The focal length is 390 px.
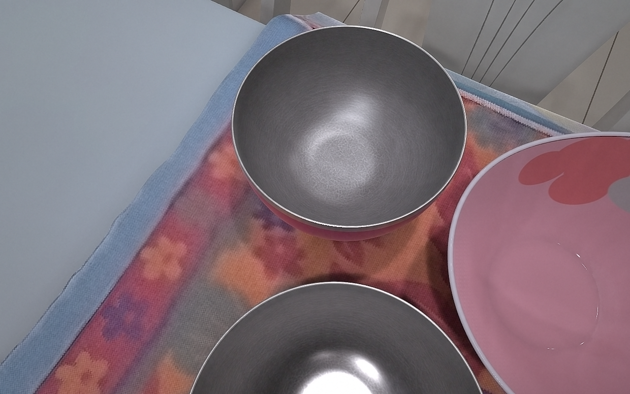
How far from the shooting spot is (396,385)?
19.9cm

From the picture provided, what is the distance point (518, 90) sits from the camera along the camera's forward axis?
0.521 metres

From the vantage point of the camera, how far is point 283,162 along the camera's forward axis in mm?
245

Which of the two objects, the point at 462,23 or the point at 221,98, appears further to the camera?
the point at 462,23

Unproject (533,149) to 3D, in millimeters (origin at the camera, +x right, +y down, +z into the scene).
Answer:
(111, -24, 196)

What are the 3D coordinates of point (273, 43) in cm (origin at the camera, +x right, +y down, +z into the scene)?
(-3.3, -12.0, 30.2)

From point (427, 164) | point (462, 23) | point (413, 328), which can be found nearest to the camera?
point (413, 328)

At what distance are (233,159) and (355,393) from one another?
0.539 feet

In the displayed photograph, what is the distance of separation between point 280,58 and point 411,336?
0.168m

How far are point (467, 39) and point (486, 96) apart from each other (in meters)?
0.269

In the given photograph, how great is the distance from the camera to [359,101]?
0.843ft

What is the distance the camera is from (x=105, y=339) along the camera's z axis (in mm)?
227

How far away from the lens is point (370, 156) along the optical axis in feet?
0.830

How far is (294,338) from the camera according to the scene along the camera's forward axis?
0.203m

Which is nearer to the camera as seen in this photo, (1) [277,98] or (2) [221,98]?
(1) [277,98]

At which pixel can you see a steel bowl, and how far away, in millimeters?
(347, 96), 257 millimeters

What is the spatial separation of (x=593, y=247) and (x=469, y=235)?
0.282ft

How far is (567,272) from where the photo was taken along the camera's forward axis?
23.0 centimetres
